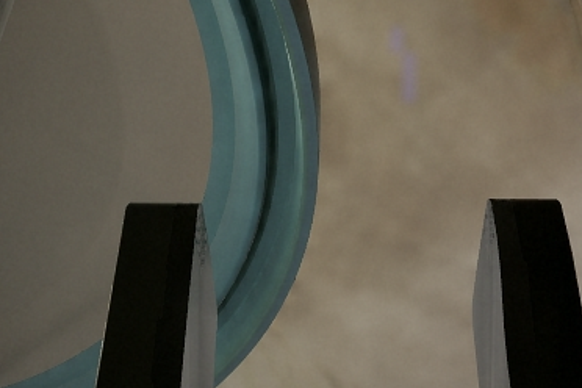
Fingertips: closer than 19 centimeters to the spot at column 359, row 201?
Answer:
No
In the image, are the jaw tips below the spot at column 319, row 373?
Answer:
No
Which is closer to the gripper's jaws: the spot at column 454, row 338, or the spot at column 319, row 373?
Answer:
spot at column 319, row 373
